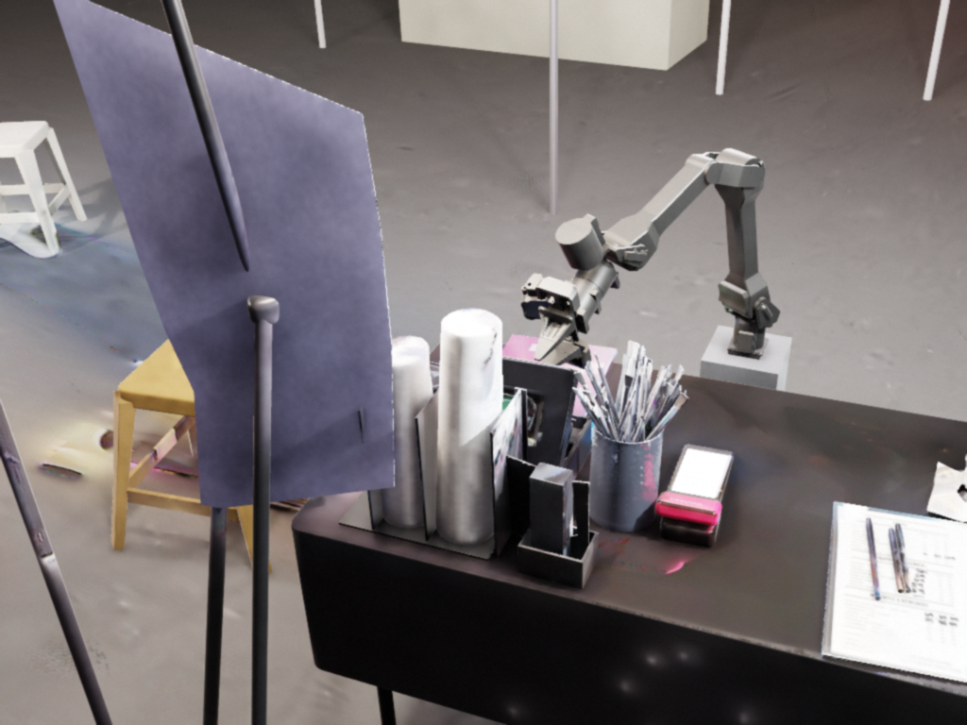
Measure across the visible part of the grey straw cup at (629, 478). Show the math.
Physical size ~ 9.9 cm
Opposite edges: (590, 476), (659, 481)
Apparent size = sqrt((659 - 590)**2 + (481 - 476)**2) = 69 px
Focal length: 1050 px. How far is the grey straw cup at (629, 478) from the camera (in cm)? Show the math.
Depth = focal length * physical size / apparent size = 1050 * 9.9 / 69 = 150.7 cm
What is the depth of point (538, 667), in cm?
151.7
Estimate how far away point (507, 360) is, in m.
1.56
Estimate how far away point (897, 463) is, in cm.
164.6
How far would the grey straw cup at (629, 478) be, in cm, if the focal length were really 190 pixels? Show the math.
Depth = focal length * physical size / apparent size = 190 * 9.9 / 69 = 27.3 cm
